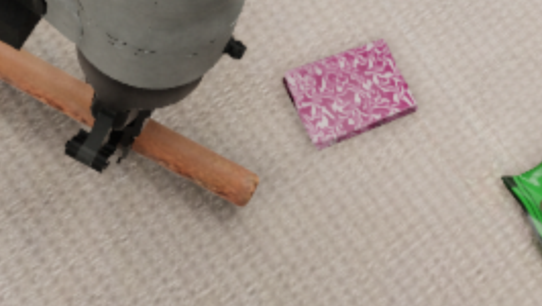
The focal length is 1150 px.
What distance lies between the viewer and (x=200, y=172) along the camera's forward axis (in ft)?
2.52

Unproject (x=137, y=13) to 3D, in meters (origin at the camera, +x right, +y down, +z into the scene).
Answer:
(-0.061, -0.064, 0.540)

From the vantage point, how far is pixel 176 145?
0.77 m

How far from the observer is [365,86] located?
849 mm

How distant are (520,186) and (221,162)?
0.23 meters

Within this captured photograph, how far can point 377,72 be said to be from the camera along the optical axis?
0.85 metres

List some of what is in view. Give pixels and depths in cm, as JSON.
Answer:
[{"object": "pink patterned rectangular block", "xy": [329, 100], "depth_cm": 84.0}]

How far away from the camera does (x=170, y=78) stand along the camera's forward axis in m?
0.60

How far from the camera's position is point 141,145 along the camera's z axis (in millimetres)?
770

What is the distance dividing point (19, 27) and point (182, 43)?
9.9cm

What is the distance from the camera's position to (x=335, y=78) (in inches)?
33.32

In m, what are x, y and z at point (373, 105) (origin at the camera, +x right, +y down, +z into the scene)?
(0.075, -0.035, 0.845)

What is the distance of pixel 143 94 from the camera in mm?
633
